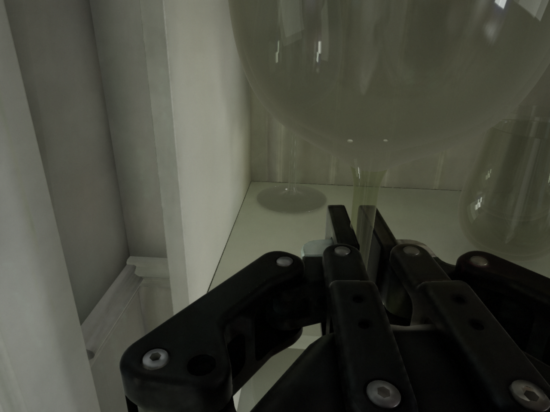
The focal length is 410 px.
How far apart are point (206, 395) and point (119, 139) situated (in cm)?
52.7

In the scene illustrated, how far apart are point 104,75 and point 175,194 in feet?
1.191

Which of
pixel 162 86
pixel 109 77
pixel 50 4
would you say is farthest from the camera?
pixel 109 77

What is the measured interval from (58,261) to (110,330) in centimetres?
14.6

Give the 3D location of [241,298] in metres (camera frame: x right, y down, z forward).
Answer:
(-0.009, 0.023, 0.103)

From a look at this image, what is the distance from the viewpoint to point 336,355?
0.290 ft

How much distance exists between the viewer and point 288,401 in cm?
7.7

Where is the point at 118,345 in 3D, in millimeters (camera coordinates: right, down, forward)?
(-223, 199, 578)

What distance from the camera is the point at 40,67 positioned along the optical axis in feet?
1.306

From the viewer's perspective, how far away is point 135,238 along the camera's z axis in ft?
2.008

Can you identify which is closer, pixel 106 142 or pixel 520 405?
pixel 520 405

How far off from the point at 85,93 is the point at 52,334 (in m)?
0.273

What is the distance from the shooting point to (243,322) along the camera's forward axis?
10.2cm

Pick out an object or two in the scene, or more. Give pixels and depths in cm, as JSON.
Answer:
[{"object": "wine glass", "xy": [269, 197], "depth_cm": 47.2}]

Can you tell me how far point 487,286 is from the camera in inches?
4.50

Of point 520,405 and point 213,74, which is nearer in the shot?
point 520,405

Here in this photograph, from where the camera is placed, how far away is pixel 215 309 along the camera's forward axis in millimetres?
99

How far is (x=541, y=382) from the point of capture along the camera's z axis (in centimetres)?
7.3
